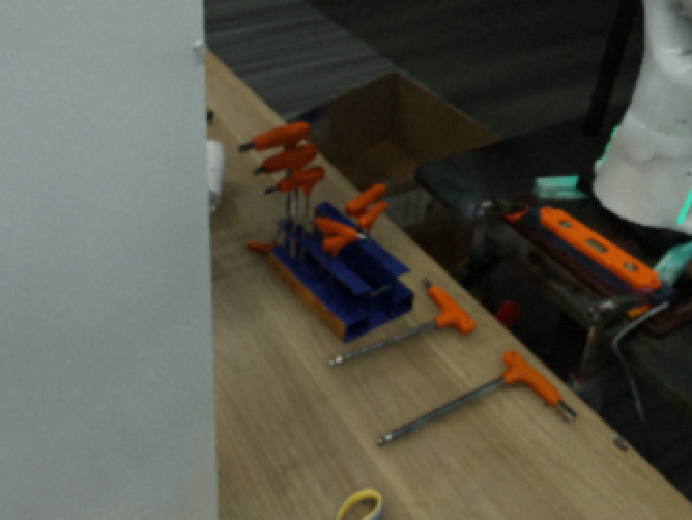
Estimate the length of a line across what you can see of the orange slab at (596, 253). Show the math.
True size ≈ 22.3 cm
Endpoints: (529, 209), (669, 302)
Size in pixels = √((669 - 529)² + (302 - 209)²) = 168 px
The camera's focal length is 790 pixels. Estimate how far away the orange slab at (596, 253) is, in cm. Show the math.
Depth = focal length · true size / size in pixels = 790 · 22.3 / 168 = 104.9 cm
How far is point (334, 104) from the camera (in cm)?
204.5
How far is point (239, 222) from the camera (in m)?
1.292
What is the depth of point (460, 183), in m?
1.267
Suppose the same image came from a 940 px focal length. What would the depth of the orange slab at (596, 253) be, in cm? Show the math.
Depth = focal length · true size / size in pixels = 940 · 22.3 / 168 = 124.8 cm
